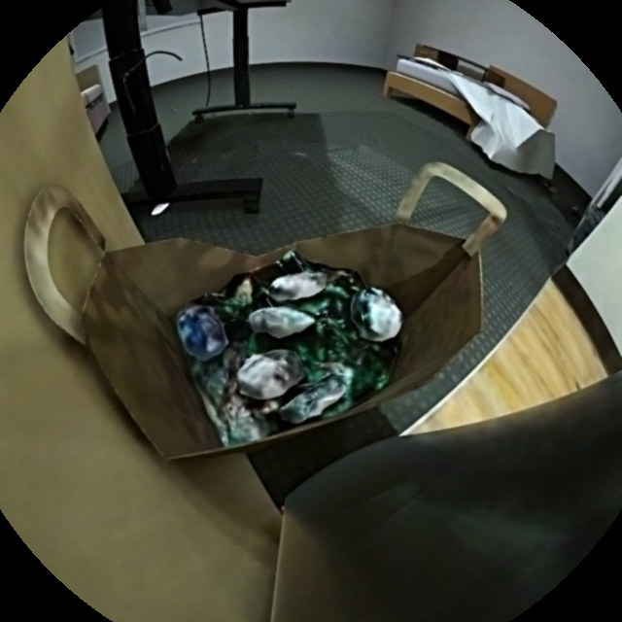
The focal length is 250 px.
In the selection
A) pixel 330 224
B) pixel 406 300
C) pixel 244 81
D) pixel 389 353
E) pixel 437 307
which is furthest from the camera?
pixel 244 81

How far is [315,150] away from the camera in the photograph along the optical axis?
93.1cm

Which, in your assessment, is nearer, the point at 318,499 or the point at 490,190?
the point at 318,499

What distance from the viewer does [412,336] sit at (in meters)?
0.279

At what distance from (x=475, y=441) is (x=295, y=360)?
0.598 ft

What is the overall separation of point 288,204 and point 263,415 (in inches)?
25.29

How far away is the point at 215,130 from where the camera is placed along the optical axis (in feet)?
3.415

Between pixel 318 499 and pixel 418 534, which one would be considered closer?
pixel 418 534

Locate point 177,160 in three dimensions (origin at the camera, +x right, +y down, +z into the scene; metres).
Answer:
(-0.583, -0.655, 0.868)

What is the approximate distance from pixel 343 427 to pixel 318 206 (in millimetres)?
607

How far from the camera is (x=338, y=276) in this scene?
347 mm

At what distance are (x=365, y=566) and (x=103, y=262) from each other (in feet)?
0.826

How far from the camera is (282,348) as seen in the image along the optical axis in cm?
27.7

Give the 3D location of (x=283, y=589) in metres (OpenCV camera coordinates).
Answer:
(-0.016, 0.163, 0.083)

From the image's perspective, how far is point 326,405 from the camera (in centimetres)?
24.8

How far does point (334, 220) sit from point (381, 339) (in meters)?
0.508

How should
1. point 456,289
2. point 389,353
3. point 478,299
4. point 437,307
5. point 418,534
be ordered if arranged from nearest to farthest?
point 418,534 < point 478,299 < point 456,289 < point 437,307 < point 389,353

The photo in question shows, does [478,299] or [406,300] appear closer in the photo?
[478,299]

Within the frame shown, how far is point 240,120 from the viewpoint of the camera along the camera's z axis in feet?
3.695

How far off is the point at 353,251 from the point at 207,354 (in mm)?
224

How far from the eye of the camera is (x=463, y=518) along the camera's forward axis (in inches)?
2.65

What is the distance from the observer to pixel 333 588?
2.60 inches

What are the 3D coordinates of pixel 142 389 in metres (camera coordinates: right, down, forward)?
(-0.110, 0.051, 0.135)
